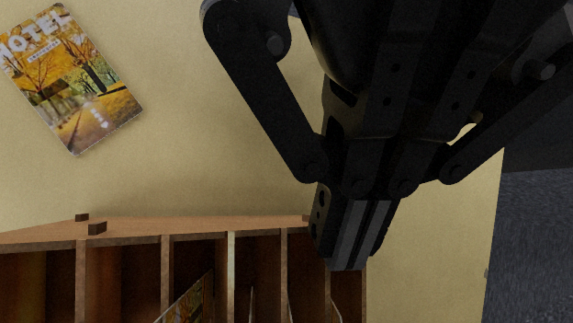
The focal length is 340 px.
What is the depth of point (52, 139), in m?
0.218
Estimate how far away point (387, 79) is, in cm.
9.1
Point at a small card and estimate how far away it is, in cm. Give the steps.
Pixel: (97, 109)
Endpoints: (21, 22), (108, 135)
Size in the image = sqrt((108 - 21)**2 + (135 - 22)**2) = 143 px
Real size ~ 8.6 cm
Distance = focal length * real size / size in the image = 340 * 8.6 / 143 = 20.4 cm
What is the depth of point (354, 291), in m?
0.179
